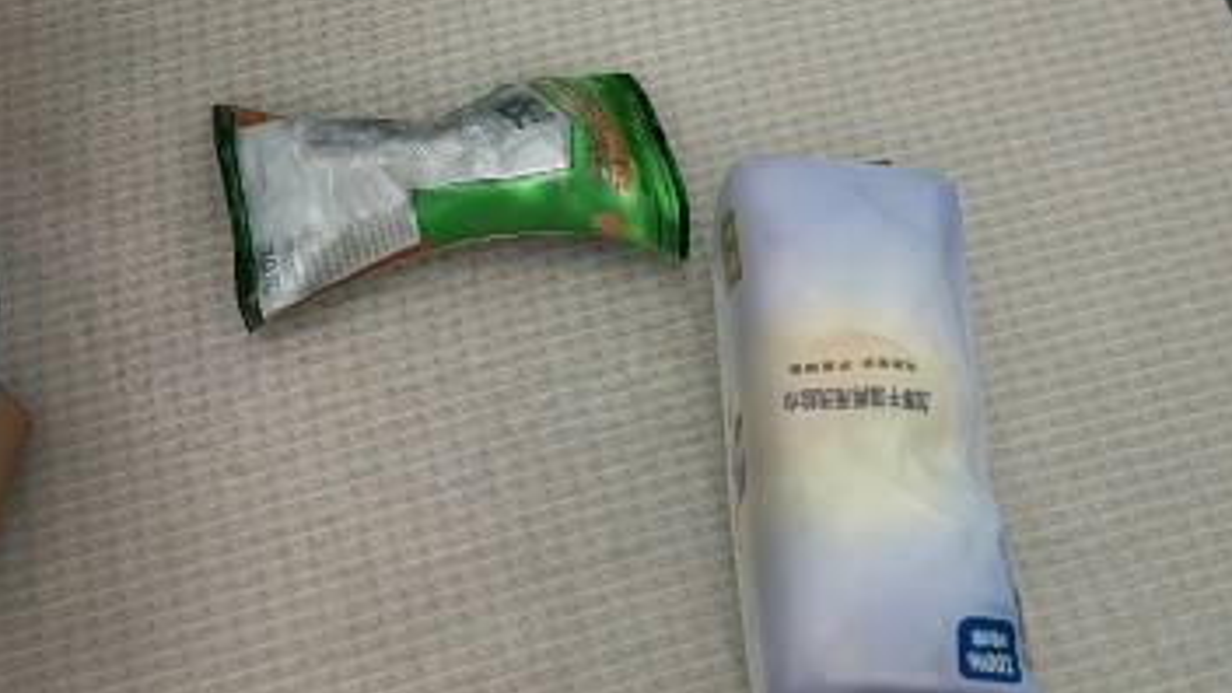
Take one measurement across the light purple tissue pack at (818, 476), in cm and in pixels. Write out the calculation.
Real span ≈ 10.1 cm
Edges: (728, 488), (986, 454)
Apparent span = sqrt((986 - 728)^2 + (488 - 454)^2) = 260 px
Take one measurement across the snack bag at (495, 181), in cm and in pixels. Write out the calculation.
Real span ≈ 19.6 cm
Edges: (231, 219), (672, 157)
Apparent span = sqrt((672 - 231)^2 + (219 - 157)^2) = 445 px
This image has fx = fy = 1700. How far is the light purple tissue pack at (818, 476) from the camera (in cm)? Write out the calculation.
Distance from the camera = focal length * real span / apparent span = 1700 * 10.1 / 260 = 66.0 cm
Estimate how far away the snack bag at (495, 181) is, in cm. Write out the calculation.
Distance from the camera = focal length * real span / apparent span = 1700 * 19.6 / 445 = 74.9 cm
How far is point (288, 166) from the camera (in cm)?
73.3
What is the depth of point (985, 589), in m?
0.603
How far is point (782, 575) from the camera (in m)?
0.609
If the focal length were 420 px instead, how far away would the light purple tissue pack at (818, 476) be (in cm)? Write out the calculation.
Distance from the camera = focal length * real span / apparent span = 420 * 10.1 / 260 = 16.3 cm
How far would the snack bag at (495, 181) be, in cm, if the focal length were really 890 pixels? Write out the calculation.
Distance from the camera = focal length * real span / apparent span = 890 * 19.6 / 445 = 39.2 cm
